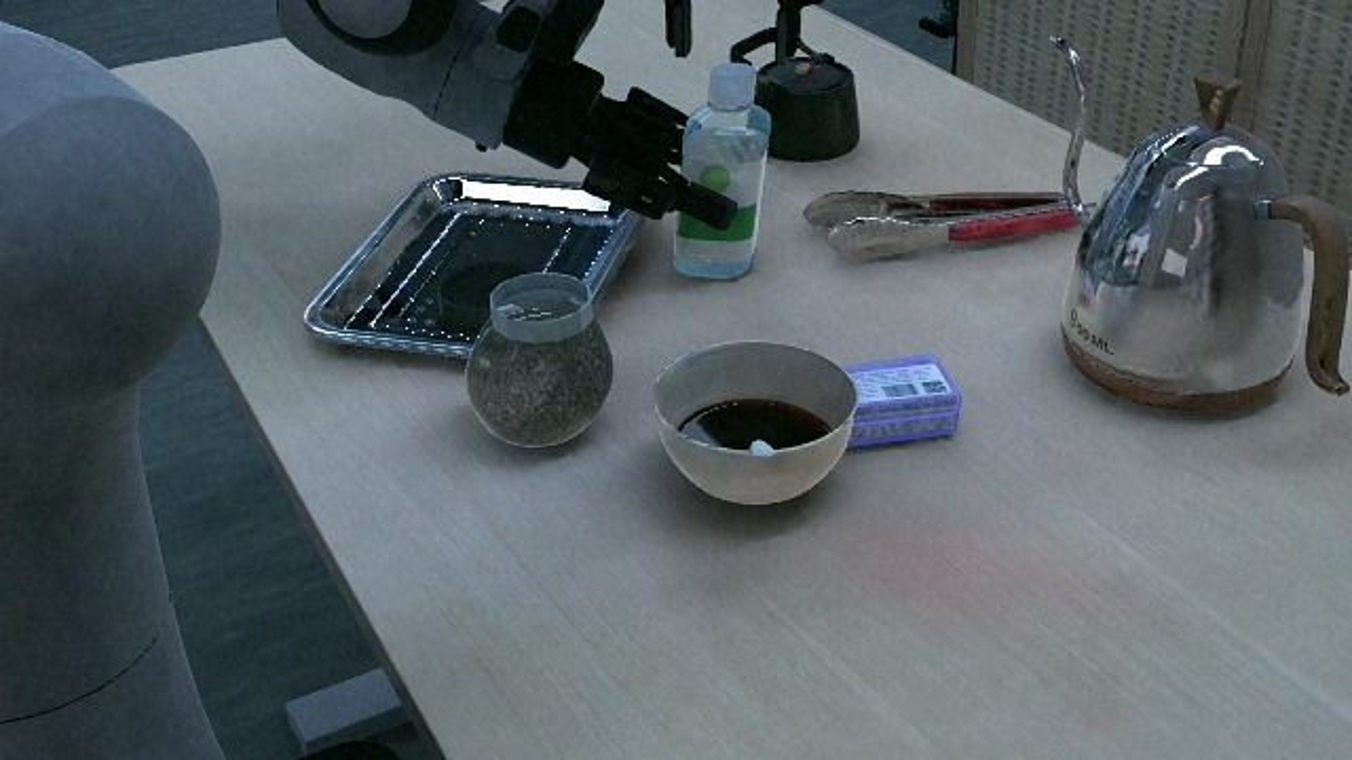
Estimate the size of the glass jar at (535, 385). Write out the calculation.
Physical span ~ 10.8 cm
Edge pixels: (515, 445), (572, 276)
Span in pixels = sqrt((572 - 515)**2 + (445 - 276)**2) = 178 px
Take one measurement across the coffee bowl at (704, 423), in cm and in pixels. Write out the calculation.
Physical span ~ 11.6 cm
Edge pixels: (650, 395), (846, 444)
Span in pixels = sqrt((846 - 650)**2 + (444 - 395)**2) = 202 px
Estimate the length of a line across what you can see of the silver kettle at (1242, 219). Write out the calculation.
Physical span ~ 15.9 cm
Edge pixels: (1080, 225), (1339, 216)
Span in pixels = sqrt((1339 - 1080)**2 + (225 - 216)**2) = 259 px
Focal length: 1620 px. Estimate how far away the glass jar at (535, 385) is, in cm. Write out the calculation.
Depth = focal length * physical span / span in pixels = 1620 * 10.8 / 178 = 98.3 cm
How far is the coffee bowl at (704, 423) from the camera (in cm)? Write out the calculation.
Depth = focal length * physical span / span in pixels = 1620 * 11.6 / 202 = 93.0 cm
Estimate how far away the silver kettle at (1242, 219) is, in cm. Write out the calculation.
Depth = focal length * physical span / span in pixels = 1620 * 15.9 / 259 = 99.5 cm
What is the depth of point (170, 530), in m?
2.078
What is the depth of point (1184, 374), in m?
0.979
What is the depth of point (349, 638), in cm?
189.7
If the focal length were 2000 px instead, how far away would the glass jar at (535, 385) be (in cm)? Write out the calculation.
Depth = focal length * physical span / span in pixels = 2000 * 10.8 / 178 = 121.3 cm
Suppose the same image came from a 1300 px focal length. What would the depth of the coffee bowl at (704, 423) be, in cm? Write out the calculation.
Depth = focal length * physical span / span in pixels = 1300 * 11.6 / 202 = 74.7 cm
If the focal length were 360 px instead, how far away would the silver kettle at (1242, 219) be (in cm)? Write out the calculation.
Depth = focal length * physical span / span in pixels = 360 * 15.9 / 259 = 22.1 cm
